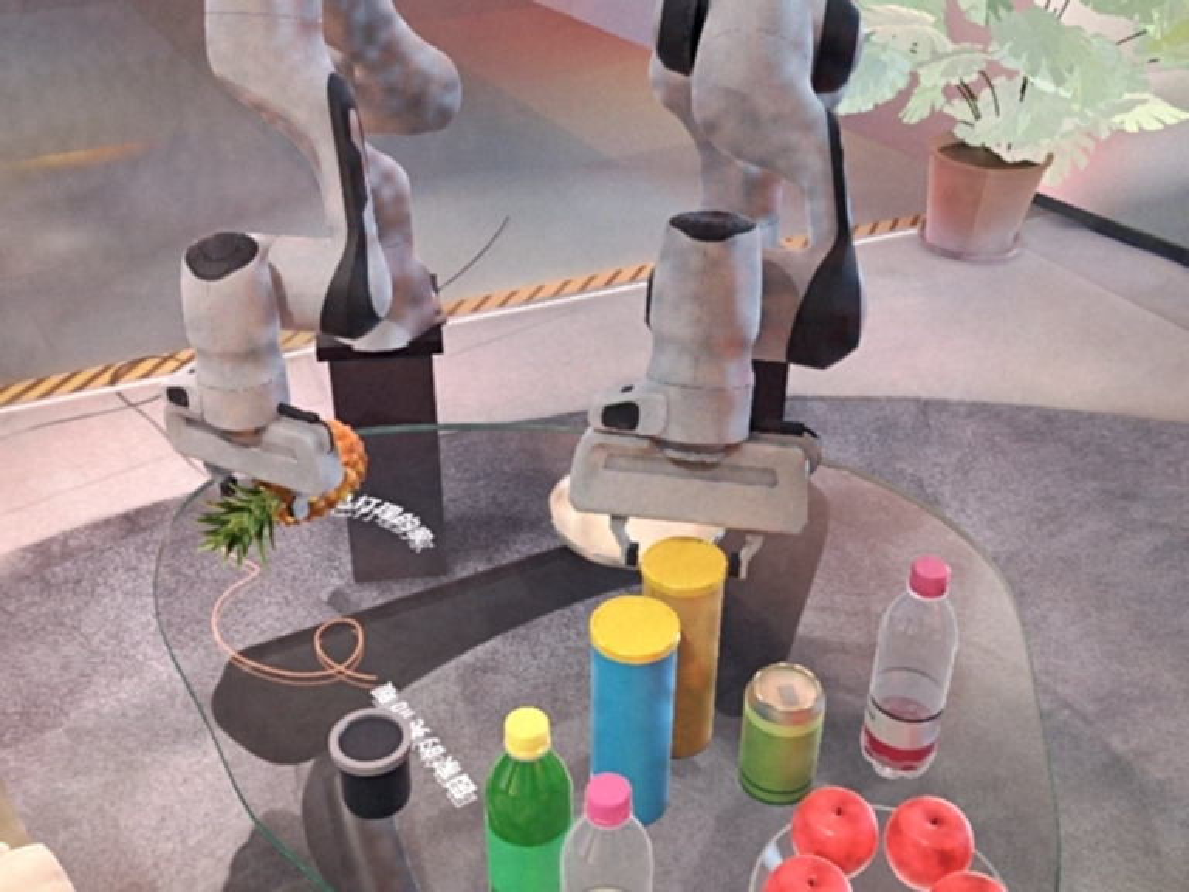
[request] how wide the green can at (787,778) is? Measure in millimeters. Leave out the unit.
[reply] 66
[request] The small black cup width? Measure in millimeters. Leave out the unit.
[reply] 65
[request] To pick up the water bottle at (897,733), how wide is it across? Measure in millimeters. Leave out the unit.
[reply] 62
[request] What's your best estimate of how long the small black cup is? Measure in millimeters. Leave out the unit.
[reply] 93
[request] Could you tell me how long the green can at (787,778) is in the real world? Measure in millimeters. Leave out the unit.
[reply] 123
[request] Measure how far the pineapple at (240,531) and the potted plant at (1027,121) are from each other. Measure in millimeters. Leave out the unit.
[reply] 2025
